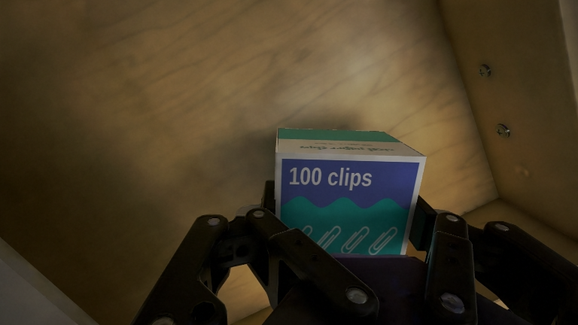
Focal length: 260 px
<question>What's the depth of the spot at pixel 178,97 in this frame in cm?</question>
<answer>about 20.2 centimetres</answer>
<question>Pick the nearer of the spot at pixel 321,226 and the spot at pixel 45,196.</question>
<answer>the spot at pixel 321,226</answer>
<question>how far away is the spot at pixel 510,34 from the camera in this shot
Answer in cm.</question>
<answer>about 14.8 centimetres</answer>
<question>Give the depth of the spot at pixel 567,165 relative to the camera. Answer in cm.</question>
<answer>about 15.8 centimetres</answer>
<question>If I'm looking through this camera, how far away is the spot at pixel 435,47 in cm?</question>
<answer>about 19.9 centimetres</answer>
<question>What's the straight distance from the spot at pixel 510,34 over to the spot at pixel 435,47 in cm?</question>
<answer>about 5.5 centimetres</answer>
<question>distance camera the spot at pixel 114,58
Answer in cm.</question>
<answer>about 19.2 centimetres</answer>
<question>How far is the spot at pixel 114,58 from the spot at pixel 178,97 in cm?</question>
<answer>about 5.1 centimetres</answer>
